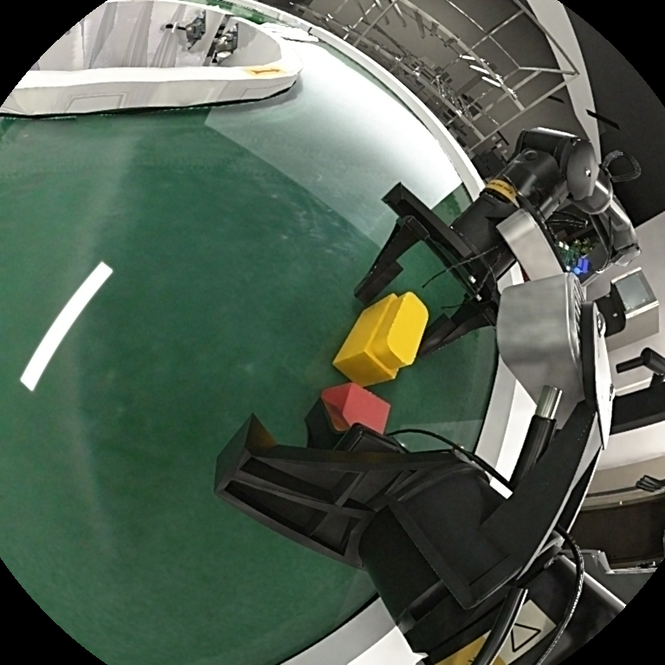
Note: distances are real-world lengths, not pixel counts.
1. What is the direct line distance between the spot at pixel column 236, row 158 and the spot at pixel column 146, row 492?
0.284 m.
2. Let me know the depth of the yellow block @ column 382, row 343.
0.173 m.
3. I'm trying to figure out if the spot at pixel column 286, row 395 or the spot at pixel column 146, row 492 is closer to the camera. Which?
The spot at pixel column 146, row 492.
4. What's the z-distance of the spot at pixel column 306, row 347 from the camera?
0.202 m.
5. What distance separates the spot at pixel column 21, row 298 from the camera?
0.093 m.
